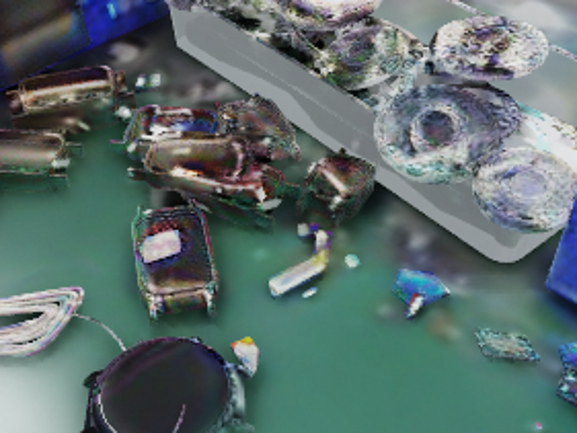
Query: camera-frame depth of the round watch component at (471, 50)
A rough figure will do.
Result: 34 cm
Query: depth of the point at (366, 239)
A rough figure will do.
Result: 30 cm
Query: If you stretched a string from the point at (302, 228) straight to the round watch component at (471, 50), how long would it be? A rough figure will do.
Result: 11 cm
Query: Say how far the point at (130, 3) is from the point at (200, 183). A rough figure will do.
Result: 15 cm
